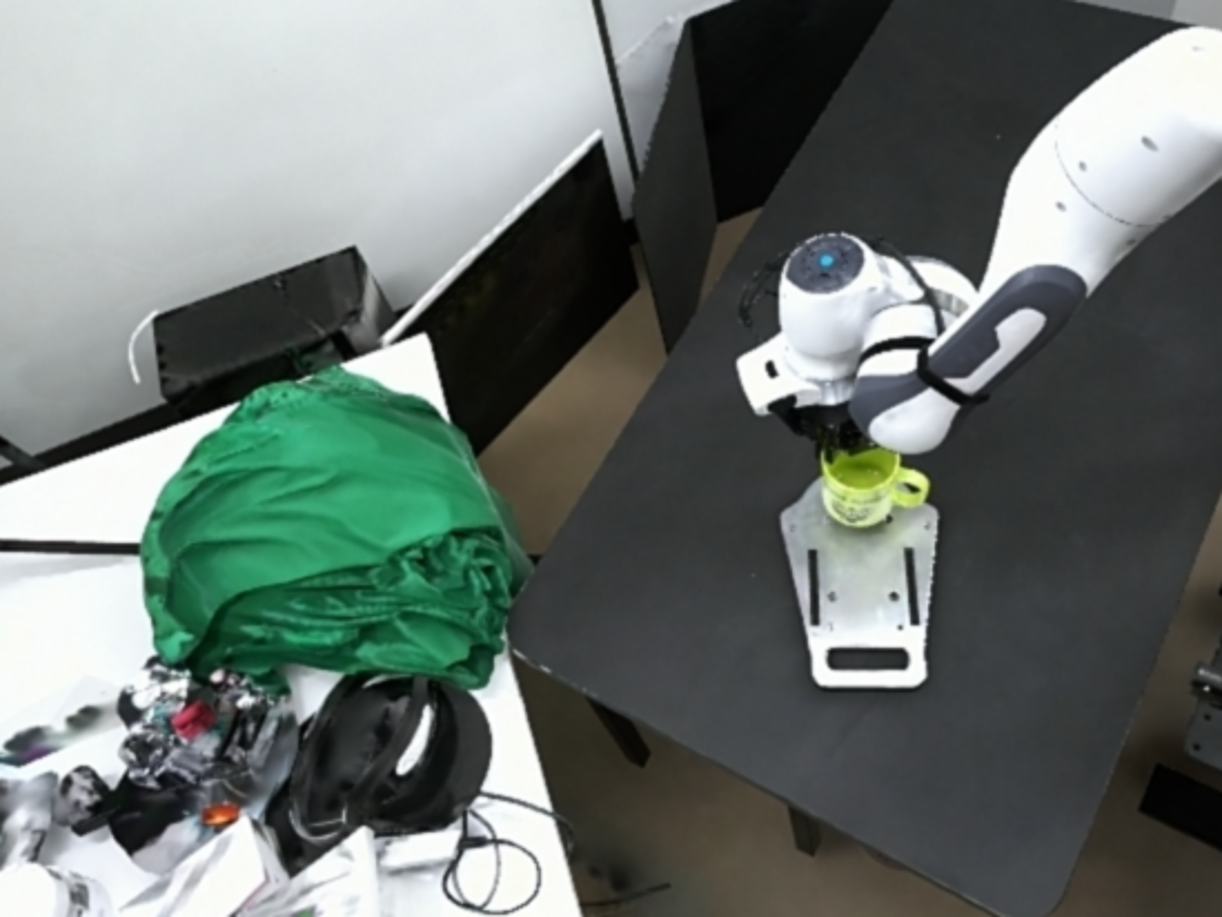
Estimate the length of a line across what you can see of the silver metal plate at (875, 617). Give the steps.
True span ≈ 15.4 cm
Edges: (795, 584), (929, 584)
Apparent span = 929 - 795 = 134 px
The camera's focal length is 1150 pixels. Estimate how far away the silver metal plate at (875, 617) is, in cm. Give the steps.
Distance = focal length * true span / apparent span = 1150 * 15.4 / 134 = 132.2 cm
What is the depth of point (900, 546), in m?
1.368
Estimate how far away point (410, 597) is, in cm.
138.8
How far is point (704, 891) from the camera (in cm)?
189.3
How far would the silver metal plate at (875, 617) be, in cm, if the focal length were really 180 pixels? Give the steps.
Distance = focal length * true span / apparent span = 180 * 15.4 / 134 = 20.7 cm
